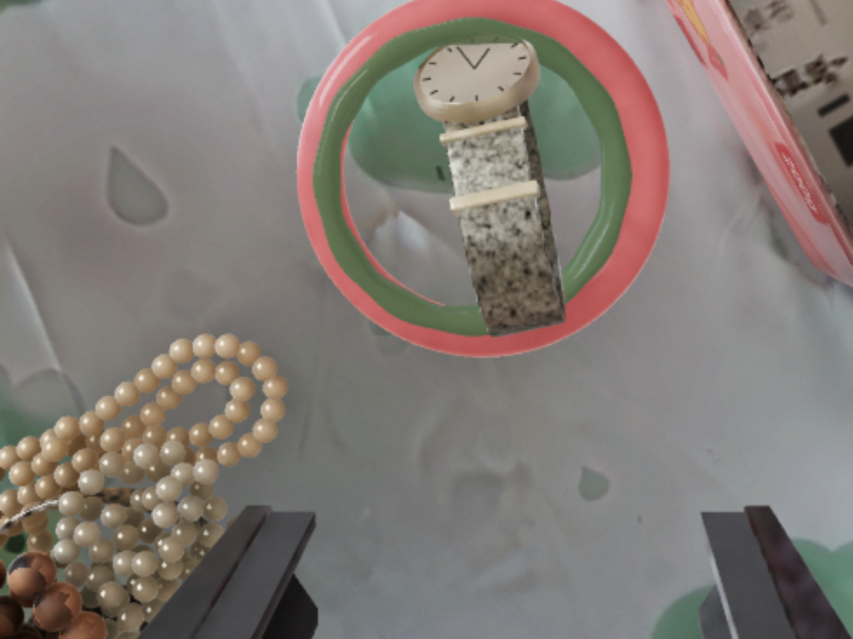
Q: The white bead bracelet @ (98,579): how far in front of the fingers, along the direction the hand points (centimetres)?
A: 3.6
Q: need to line up on the white bead bracelet @ (98,579), how much each way
Give it in centimetres.
A: left 8.7 / down 2.3
Q: Distance from the end of the fingers to the green bangle @ (367,280), please. Give it in centimetres.
A: 6.9
Q: What left-right shift would put the TCP in line with the cream-gold bead necklace (centimetres)?
A: left 9.7
Q: What is the separation between the fingertips and the wristwatch (centimetres)?
A: 6.2
